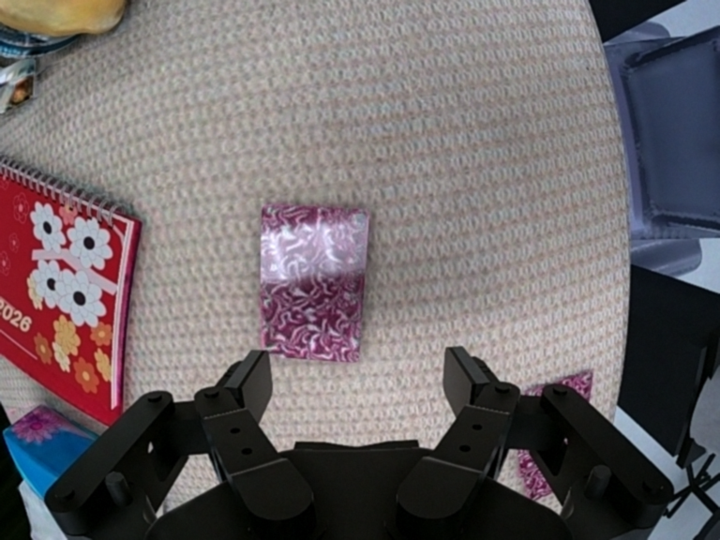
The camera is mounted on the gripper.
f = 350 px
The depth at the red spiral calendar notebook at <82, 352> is 19 cm.
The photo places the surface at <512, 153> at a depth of 18 cm.
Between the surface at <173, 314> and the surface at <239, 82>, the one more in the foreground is the surface at <239, 82>.
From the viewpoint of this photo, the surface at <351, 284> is 19 cm away.
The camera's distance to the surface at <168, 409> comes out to 9 cm.
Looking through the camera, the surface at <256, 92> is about 17 cm away.
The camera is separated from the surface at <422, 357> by 20 cm.
